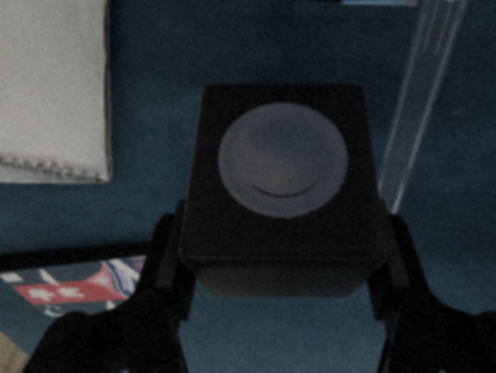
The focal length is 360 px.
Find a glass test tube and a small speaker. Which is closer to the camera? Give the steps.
Glass test tube: pixel (432, 62), depth ≈ 17.4 cm
Small speaker: pixel (298, 198), depth ≈ 11.0 cm
Depths: 11.0 < 17.4
Answer: small speaker
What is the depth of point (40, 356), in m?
0.09
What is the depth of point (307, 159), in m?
0.12
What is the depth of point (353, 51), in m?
0.19
